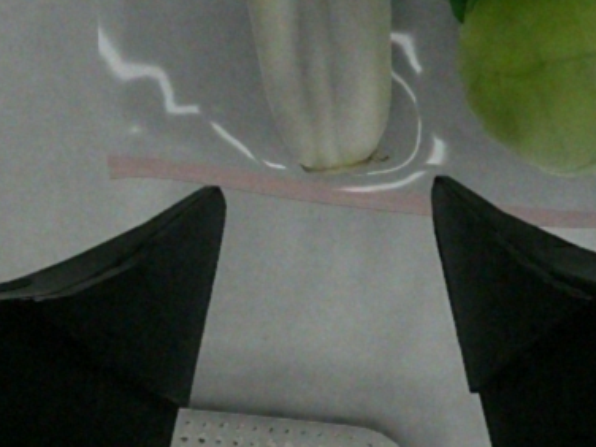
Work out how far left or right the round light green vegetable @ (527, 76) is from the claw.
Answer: Something like 6.3 cm to the right.
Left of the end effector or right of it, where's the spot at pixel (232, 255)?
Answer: Hmm, left.
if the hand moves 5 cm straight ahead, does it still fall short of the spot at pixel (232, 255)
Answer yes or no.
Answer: no
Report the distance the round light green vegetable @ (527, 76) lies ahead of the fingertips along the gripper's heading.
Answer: I'd say 2.3 cm.
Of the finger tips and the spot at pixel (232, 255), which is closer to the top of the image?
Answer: The finger tips are closer to the top edge than the spot at pixel (232, 255).
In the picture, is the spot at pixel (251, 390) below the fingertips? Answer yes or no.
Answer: Yes.
